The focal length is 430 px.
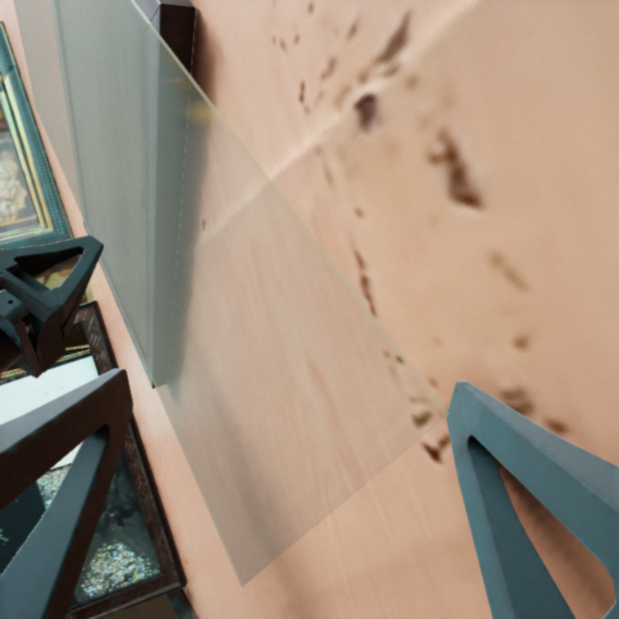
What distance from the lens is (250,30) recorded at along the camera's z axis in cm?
16.3

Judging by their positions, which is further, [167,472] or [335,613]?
[167,472]

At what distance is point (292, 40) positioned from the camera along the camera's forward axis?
0.14m

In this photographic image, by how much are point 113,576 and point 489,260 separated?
36.60 inches

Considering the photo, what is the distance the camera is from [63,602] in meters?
0.09

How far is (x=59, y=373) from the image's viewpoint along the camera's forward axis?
786 millimetres

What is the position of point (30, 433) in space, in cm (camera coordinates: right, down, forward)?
(-4.9, 2.2, 7.5)

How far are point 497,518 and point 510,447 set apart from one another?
0.02m

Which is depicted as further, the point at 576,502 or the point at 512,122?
the point at 512,122

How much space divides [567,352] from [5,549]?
98.9 centimetres

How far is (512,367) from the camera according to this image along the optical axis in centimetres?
10.8

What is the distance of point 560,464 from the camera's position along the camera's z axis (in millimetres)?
74

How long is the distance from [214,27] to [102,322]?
27.39 inches

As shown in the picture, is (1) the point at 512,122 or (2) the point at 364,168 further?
(2) the point at 364,168

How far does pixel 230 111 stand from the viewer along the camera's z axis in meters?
0.19

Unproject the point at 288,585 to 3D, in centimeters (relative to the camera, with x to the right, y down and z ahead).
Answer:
(-1.5, 19.4, 30.2)

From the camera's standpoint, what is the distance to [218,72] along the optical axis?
0.632 feet
